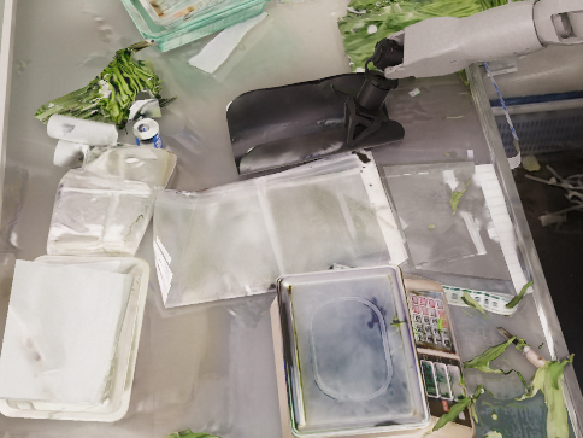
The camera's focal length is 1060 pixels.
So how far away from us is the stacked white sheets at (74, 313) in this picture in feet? 7 feet
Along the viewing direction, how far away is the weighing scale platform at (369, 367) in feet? 7 feet
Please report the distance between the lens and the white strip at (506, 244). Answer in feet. 7 feet
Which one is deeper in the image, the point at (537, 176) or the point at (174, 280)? the point at (537, 176)
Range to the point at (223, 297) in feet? 7 feet
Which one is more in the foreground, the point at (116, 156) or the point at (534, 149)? the point at (116, 156)
